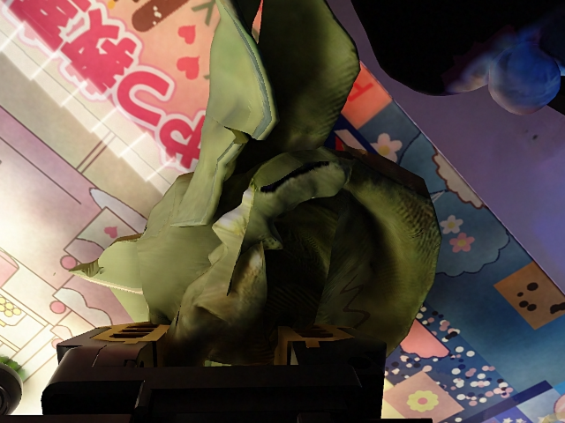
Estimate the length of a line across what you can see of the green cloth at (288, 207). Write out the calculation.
Physical size ≈ 9.2 cm
Edges: (198, 158), (432, 285)
Size in the image = √((432 - 198)² + (285 - 158)²) = 266 px
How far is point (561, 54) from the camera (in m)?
0.408
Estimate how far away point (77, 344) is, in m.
0.130
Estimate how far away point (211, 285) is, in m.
0.149
